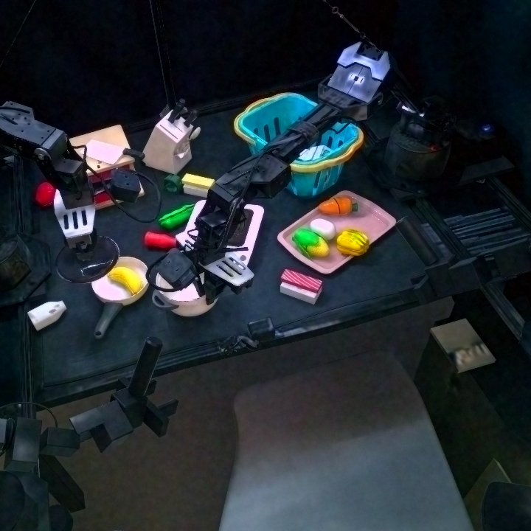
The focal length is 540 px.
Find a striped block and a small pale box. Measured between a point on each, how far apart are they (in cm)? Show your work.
Striped block: pixel (309, 284), depth ~ 102.5 cm
Small pale box: pixel (476, 352), depth ~ 116.6 cm
Offset across the image ~ 41.4 cm
Depth offset = 116.6 - 102.5 = 14.1 cm
Total distance = sqrt(offset across the image**2 + depth offset**2) = sqrt(41.4**2 + 14.1**2) = 43.7 cm
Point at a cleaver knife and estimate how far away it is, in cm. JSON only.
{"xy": [98, 153], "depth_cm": 123.5}
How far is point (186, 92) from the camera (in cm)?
145.3
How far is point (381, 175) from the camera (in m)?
1.202
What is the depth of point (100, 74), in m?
1.358
